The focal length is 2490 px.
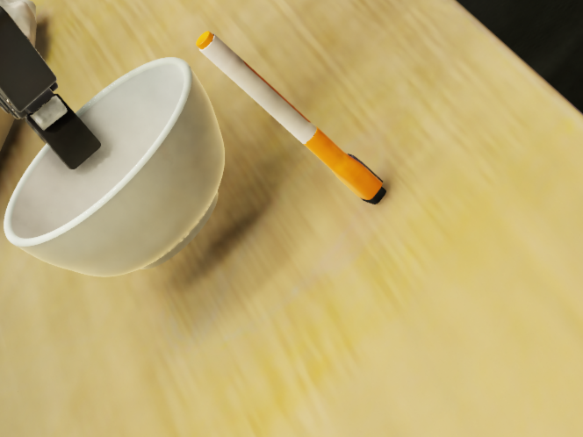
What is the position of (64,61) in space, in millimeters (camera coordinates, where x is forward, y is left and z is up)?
(1707, 155, 107)

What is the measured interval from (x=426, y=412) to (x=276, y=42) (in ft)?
1.452

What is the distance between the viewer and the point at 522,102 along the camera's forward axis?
1168 millimetres

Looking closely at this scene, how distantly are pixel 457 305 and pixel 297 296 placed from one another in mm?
140

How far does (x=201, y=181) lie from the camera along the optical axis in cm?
125.3

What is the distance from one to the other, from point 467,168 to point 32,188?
0.271 meters

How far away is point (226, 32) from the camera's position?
59.63 inches

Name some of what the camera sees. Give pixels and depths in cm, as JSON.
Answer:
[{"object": "pen", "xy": [253, 87], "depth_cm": 117.7}, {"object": "small white bowl", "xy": [109, 203], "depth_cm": 122.4}]

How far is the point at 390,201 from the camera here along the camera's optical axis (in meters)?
1.202

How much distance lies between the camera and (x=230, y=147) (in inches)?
54.79

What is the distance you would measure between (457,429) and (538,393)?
0.044m

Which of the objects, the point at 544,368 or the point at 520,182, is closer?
the point at 544,368

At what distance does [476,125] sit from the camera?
118.8 cm

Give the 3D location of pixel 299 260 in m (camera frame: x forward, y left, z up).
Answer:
(1.233, -0.004, -0.021)

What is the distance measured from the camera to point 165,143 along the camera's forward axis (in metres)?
1.230

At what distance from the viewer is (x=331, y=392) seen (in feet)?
3.674

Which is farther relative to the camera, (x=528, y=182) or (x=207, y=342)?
(x=207, y=342)

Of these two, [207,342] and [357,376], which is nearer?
[357,376]
